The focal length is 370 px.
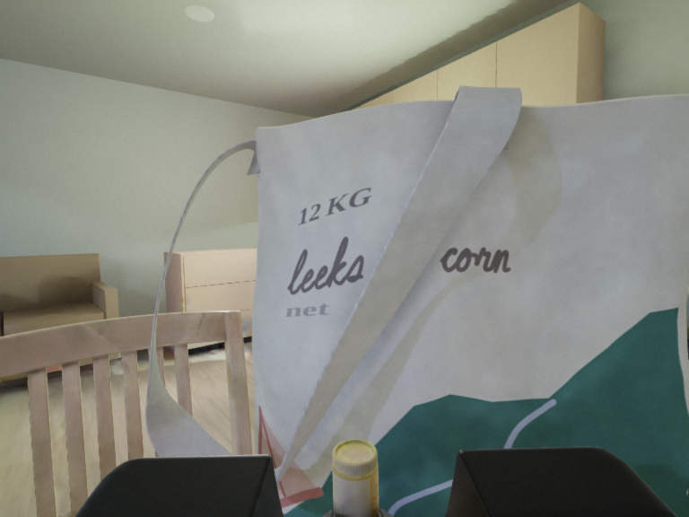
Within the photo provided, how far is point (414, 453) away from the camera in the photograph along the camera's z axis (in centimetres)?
21.6

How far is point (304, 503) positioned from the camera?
26.1 cm

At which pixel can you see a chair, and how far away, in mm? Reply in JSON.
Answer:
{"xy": [82, 343], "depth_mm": 674}

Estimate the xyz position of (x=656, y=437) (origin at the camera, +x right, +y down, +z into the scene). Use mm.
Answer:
(179, 103, 212)

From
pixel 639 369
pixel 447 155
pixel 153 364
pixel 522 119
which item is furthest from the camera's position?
pixel 153 364

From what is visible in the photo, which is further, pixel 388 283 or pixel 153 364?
pixel 153 364

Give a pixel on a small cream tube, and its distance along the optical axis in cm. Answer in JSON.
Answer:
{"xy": [364, 487], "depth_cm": 12.3}

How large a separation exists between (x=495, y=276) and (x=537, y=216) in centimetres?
4.1

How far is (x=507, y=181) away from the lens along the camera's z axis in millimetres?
204

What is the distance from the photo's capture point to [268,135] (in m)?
0.24

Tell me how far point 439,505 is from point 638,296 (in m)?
0.17

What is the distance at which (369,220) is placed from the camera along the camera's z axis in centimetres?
20.9

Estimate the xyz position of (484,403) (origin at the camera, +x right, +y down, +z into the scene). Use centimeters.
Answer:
(8.2, 8.5, 21.7)

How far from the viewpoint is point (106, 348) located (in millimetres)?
695

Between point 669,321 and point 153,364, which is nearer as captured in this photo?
point 669,321

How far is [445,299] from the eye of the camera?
20.0cm

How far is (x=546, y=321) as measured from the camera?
0.734ft

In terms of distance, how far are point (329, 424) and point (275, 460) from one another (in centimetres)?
7.7

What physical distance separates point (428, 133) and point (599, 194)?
102 millimetres
